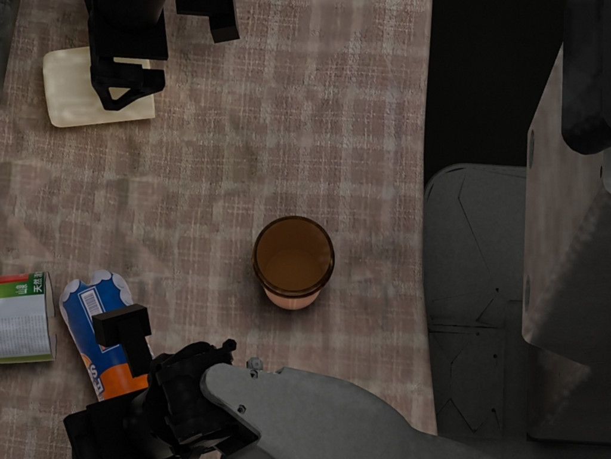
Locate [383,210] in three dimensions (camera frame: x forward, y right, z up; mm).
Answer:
(1962, 75, 19)

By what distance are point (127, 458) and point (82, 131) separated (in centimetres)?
41.3

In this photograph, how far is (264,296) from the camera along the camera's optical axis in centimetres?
193.8

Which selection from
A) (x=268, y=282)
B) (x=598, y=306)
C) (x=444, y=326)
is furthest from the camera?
(x=444, y=326)

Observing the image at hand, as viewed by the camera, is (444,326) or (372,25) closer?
(372,25)

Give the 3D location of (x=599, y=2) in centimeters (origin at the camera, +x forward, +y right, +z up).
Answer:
(116.3, 16.7, 12.8)

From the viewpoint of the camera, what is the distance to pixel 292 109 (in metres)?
1.986

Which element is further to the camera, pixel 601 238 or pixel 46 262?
pixel 46 262

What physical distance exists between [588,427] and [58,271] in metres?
0.539

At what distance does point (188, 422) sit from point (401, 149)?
0.502m

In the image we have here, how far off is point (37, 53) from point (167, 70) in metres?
0.128

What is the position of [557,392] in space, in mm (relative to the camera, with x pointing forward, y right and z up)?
(1856, 228, -147)

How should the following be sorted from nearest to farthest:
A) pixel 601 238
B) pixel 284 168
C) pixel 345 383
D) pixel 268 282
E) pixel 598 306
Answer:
pixel 601 238, pixel 598 306, pixel 345 383, pixel 268 282, pixel 284 168

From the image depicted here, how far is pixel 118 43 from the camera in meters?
1.829

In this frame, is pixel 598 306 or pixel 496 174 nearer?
pixel 598 306

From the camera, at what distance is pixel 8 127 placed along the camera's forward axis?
197.9 centimetres

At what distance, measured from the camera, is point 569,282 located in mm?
1441

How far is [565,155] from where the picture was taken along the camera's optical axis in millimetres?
1426

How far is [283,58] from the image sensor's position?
2000 mm

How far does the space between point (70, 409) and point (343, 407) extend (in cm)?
40.0

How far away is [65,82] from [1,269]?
0.188 m

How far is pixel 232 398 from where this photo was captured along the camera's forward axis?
155.9 cm

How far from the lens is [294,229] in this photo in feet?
6.177
